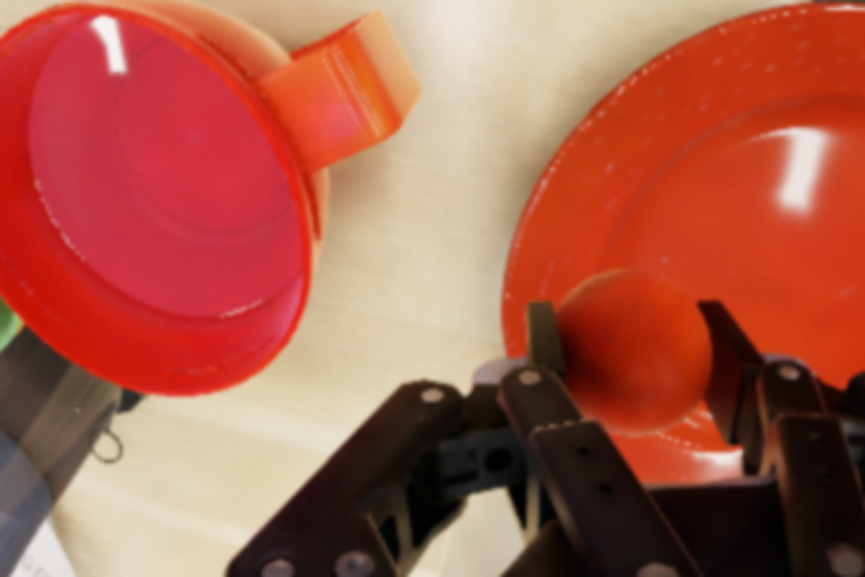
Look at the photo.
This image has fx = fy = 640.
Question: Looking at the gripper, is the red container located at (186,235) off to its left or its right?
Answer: Left.

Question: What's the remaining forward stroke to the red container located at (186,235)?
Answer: 5.7 cm.

